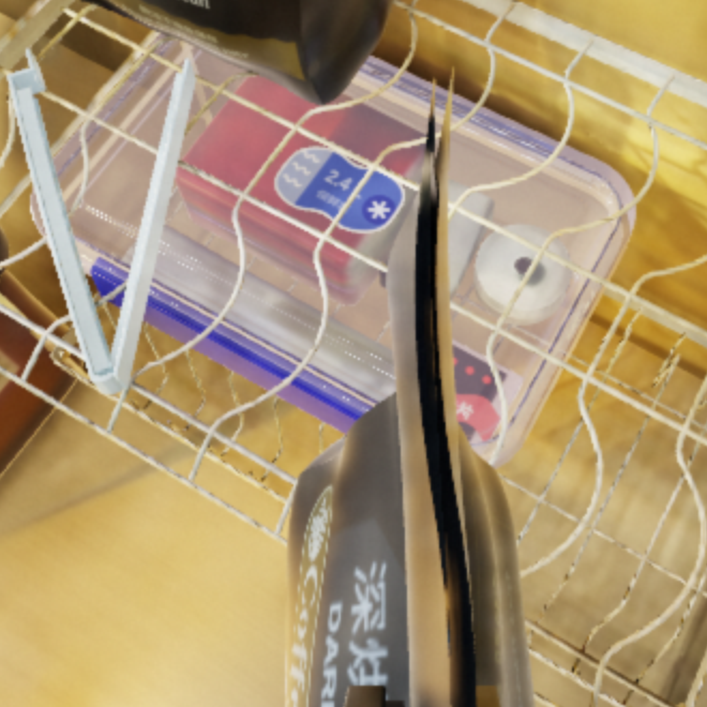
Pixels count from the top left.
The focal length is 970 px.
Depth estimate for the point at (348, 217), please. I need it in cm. 45.0 centimeters
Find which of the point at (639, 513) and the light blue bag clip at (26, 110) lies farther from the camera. the point at (639, 513)
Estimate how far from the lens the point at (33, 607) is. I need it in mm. 611 millimeters
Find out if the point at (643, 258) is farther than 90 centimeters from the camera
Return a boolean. false
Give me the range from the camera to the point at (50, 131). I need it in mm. 724 millimeters
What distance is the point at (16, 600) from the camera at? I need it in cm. 61.3 centimeters
